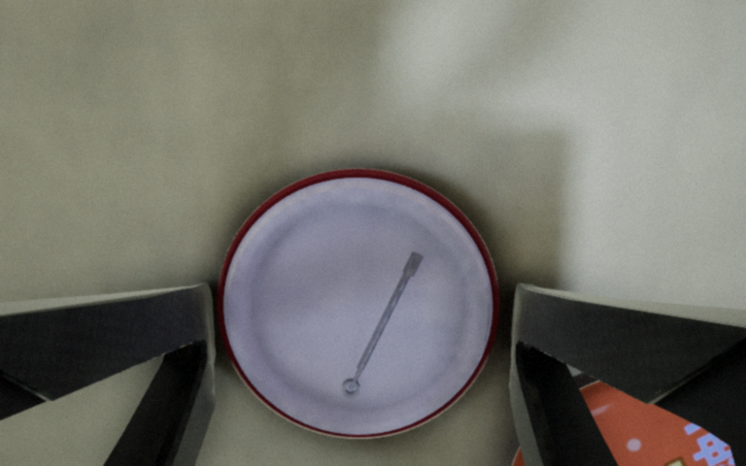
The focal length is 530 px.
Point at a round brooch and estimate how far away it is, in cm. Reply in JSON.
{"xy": [343, 293], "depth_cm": 9.3}
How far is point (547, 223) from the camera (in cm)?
9.6
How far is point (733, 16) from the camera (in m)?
0.089
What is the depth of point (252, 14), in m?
0.089
